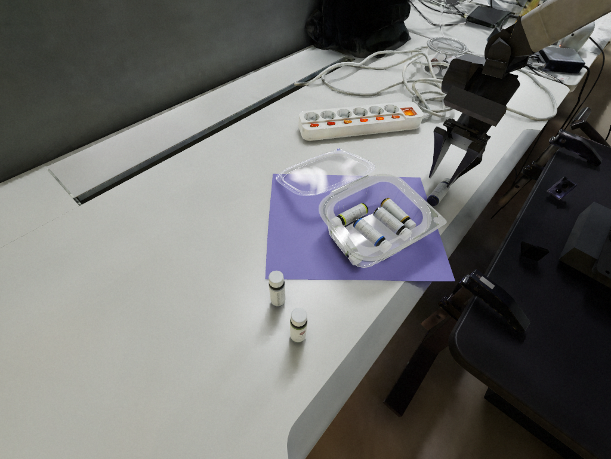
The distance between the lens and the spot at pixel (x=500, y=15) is 124.5 centimeters.
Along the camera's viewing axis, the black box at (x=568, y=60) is 101.0 centimeters out.
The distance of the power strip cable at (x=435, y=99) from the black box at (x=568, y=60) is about 54.5 centimeters.
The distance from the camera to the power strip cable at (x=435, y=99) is 87.4 centimeters.
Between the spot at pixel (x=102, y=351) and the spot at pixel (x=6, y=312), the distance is 17.6 centimeters.
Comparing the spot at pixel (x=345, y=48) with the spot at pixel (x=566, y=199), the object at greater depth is the spot at pixel (x=345, y=48).
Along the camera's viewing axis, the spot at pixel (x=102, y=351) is 44.1 centimeters out.
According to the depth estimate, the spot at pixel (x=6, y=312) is 47.1 centimeters from the camera.
